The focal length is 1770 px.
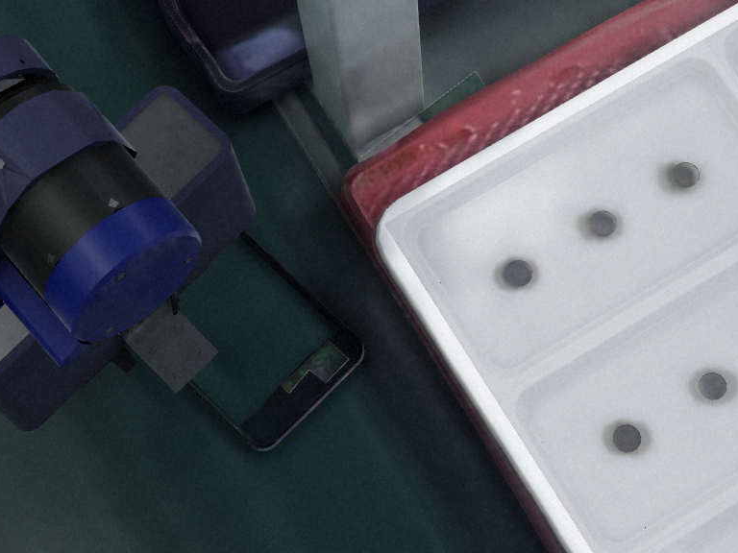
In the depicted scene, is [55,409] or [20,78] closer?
[20,78]

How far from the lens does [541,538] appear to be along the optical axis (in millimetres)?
865

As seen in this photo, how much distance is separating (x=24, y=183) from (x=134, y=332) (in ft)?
0.766

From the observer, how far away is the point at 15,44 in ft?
1.987

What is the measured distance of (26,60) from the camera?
0.602 metres

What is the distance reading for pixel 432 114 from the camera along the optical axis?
3.070ft

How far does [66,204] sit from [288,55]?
392 mm

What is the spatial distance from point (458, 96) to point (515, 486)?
0.212 meters

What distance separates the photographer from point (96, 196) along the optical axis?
1.888 ft

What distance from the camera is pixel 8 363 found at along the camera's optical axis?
73.0cm

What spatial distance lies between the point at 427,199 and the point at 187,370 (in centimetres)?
15.3

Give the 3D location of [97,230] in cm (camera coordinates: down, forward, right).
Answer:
(-1.5, 57.1, -8.7)

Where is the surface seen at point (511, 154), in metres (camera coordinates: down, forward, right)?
(-0.061, 0.881, 0.071)

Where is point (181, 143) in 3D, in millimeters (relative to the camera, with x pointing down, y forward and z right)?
(-57, 754, -80)

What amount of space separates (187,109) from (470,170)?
0.580 feet

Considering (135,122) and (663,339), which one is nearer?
(135,122)

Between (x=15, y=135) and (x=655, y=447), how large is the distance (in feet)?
1.277

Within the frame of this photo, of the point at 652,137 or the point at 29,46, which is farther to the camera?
the point at 652,137

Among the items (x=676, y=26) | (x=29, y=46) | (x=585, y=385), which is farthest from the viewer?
(x=676, y=26)

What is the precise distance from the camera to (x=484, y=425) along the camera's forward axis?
0.853 metres

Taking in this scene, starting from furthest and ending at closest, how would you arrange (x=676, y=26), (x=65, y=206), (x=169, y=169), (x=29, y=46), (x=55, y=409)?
(x=676, y=26)
(x=55, y=409)
(x=169, y=169)
(x=29, y=46)
(x=65, y=206)

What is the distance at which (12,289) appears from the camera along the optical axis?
602 mm

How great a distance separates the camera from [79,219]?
0.572m
